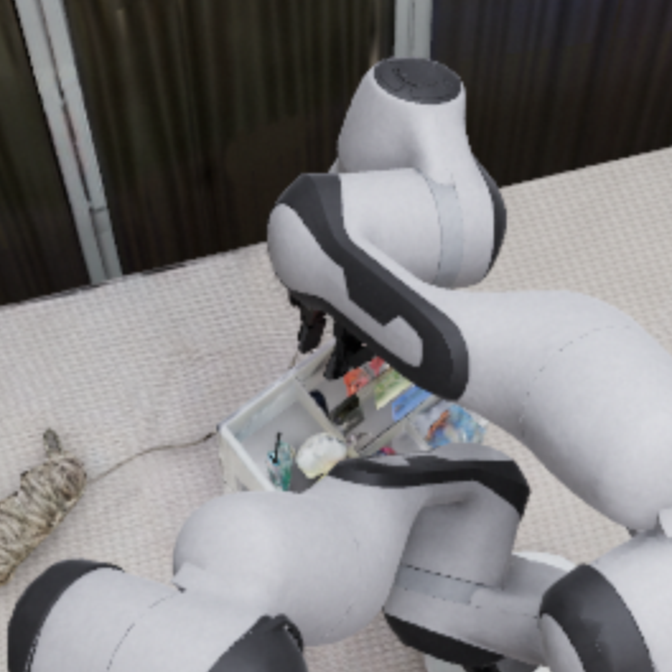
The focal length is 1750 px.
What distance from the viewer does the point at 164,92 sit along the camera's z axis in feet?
6.436

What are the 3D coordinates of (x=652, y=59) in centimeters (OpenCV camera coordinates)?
(39.7, -34.4, 222.8)

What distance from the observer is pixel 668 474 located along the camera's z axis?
3.491 ft

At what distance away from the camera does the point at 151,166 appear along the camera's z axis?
2063 millimetres

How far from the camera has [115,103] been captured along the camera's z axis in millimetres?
1928

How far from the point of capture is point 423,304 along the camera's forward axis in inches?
46.98

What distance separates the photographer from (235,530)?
3.807 ft

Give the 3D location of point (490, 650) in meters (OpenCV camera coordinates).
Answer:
(0.129, 0.264, 1.455)

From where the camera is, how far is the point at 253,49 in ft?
6.528

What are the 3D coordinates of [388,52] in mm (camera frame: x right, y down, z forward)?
(63, -339, 2144)

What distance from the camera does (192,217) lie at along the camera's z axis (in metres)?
2.201

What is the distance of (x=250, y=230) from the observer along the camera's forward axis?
2.305 metres
